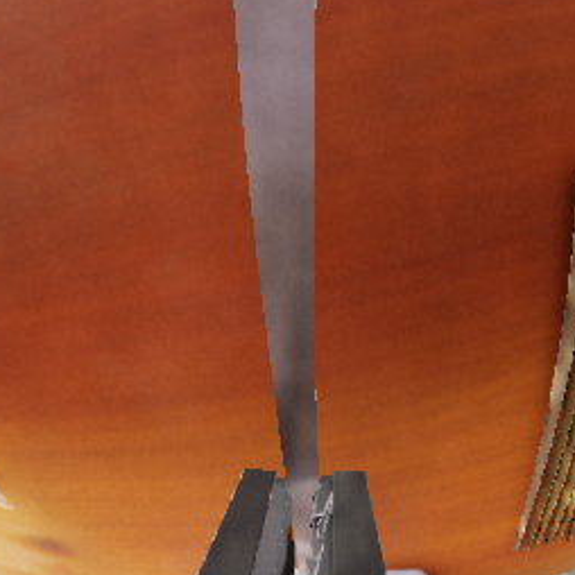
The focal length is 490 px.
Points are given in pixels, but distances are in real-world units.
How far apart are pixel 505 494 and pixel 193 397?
155 millimetres

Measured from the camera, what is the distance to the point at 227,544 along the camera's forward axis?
7.0cm

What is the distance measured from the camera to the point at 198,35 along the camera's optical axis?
118 millimetres

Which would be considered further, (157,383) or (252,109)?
(157,383)

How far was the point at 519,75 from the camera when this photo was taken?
118 millimetres

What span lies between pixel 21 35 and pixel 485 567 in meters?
0.34

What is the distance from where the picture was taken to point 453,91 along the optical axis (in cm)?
12.2

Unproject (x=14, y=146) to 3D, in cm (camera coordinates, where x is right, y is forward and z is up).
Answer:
(-8.9, 13.6, 4.1)

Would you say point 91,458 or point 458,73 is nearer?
point 458,73

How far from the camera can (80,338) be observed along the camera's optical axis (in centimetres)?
17.2

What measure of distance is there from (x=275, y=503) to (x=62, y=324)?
0.12 meters

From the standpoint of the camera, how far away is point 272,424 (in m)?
0.19

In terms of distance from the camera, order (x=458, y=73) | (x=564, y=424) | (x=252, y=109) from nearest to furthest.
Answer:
(x=252, y=109), (x=458, y=73), (x=564, y=424)

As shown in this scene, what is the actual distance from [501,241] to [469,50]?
6.0cm

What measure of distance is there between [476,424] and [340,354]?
0.07 m

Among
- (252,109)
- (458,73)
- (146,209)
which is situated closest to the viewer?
(252,109)

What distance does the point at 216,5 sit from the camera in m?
0.11

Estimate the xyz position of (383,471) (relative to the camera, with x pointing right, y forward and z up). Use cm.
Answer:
(3.9, 20.0, -8.1)

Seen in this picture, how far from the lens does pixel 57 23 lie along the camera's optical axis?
0.12 m

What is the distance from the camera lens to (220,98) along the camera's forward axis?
0.13 metres

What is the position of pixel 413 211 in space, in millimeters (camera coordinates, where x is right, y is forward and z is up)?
(37, 141, 22)

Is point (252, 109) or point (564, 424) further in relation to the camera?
point (564, 424)

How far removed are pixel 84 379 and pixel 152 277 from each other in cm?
6.0
